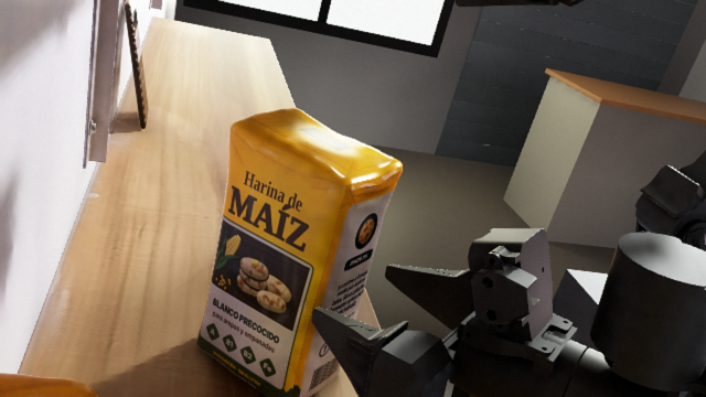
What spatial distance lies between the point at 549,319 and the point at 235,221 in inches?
8.58

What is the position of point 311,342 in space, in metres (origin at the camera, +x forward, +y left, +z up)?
(0.441, 0.029, -0.101)

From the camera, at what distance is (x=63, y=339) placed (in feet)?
1.542

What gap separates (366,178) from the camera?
0.407 metres

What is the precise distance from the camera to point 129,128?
0.859 meters

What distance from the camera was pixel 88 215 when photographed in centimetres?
63.3

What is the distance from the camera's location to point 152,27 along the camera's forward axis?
4.617ft

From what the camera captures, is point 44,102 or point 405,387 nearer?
point 405,387

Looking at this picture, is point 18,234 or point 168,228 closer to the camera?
point 18,234

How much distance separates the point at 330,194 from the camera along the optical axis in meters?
0.391

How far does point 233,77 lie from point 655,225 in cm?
80.3

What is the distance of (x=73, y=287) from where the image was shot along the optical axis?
527 mm

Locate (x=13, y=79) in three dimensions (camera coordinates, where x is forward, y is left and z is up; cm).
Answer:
(32.7, 17.7, 6.2)

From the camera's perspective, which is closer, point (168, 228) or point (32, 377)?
point (32, 377)

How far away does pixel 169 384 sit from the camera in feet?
1.494

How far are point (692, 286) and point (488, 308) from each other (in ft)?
0.323

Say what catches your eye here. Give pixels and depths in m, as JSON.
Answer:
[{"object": "food pack", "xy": [338, 185], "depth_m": 0.387}, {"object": "shelf bracket", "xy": [96, 133], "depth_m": 0.636}]

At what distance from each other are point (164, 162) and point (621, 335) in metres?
0.613
